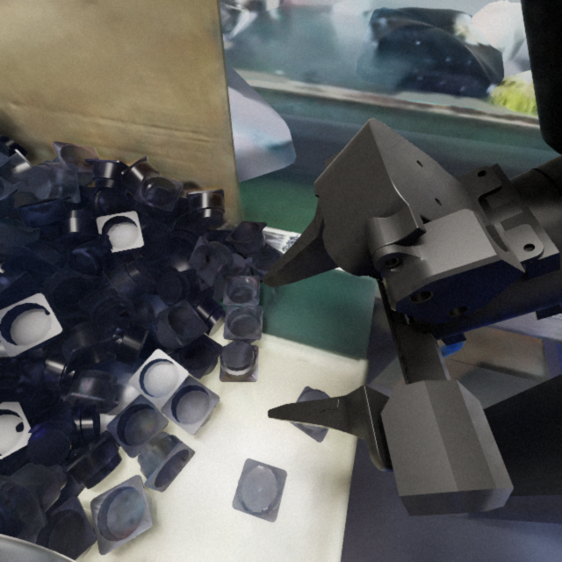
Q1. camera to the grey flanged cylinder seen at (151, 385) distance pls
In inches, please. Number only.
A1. 13.7

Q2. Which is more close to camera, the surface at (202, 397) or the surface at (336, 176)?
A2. surface at (336, 176)

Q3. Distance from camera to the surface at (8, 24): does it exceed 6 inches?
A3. yep

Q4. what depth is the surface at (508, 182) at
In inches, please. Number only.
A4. 5.2

